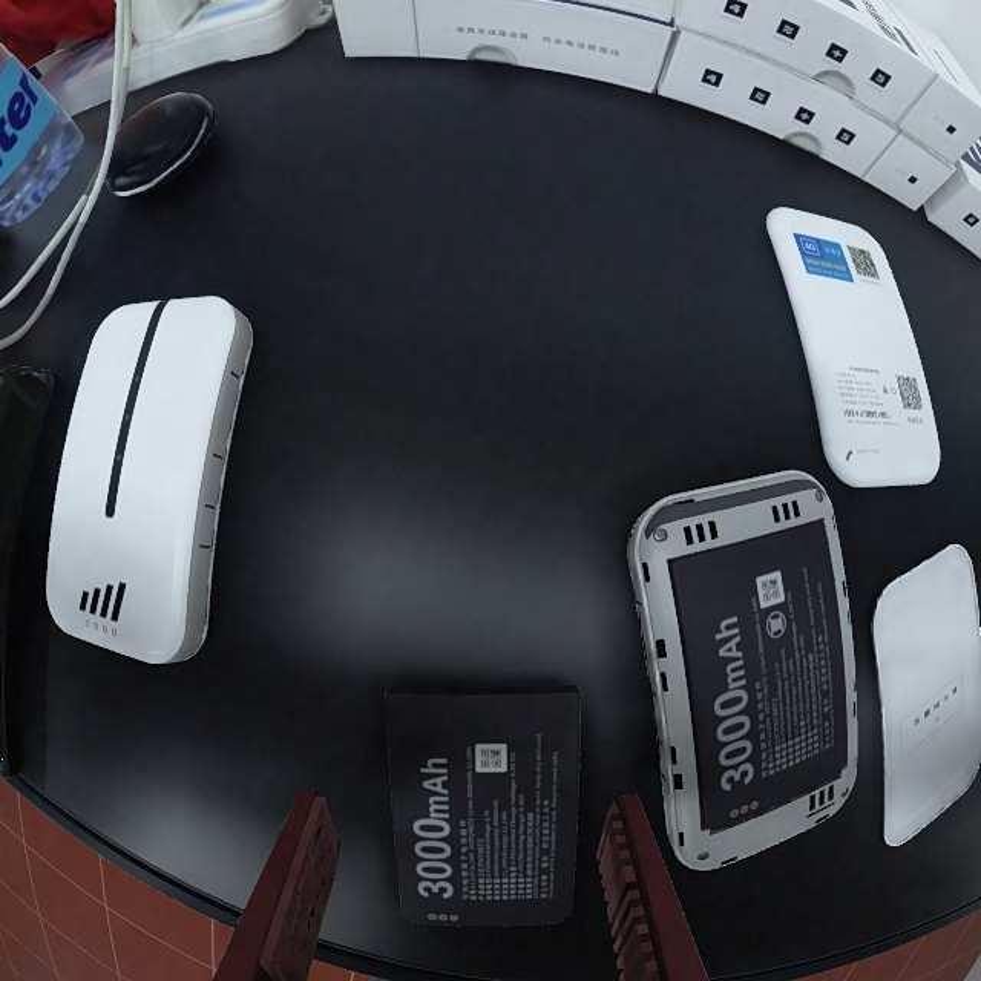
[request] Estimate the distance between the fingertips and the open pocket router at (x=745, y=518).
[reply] 10.0 cm.
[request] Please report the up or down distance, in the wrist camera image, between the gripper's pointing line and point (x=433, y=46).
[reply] 24.5 cm up.
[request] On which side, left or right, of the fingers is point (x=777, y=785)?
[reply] Right.
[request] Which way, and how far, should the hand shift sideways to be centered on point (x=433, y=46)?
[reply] 2.0 cm left.
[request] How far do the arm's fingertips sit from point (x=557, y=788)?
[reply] 2.7 cm.
